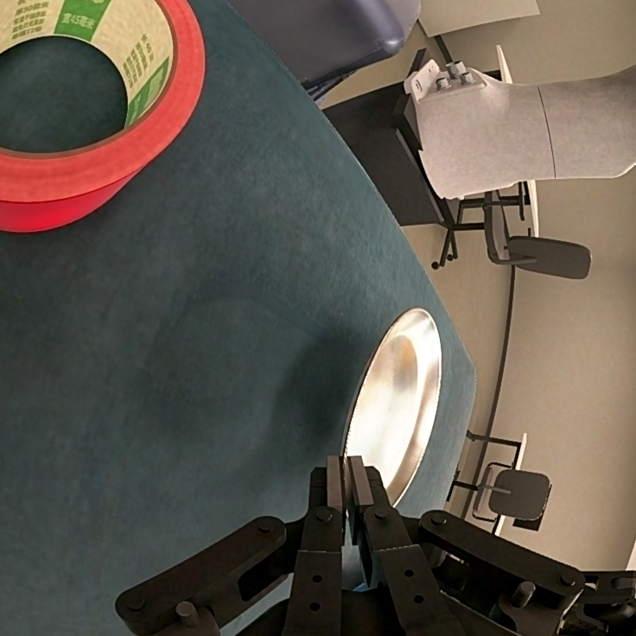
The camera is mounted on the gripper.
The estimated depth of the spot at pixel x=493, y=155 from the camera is 27 centimeters.
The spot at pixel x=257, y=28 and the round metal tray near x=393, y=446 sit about 42 centimeters from each other.
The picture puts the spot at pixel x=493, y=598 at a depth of 6 centimeters.
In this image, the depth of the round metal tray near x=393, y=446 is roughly 21 centimeters.
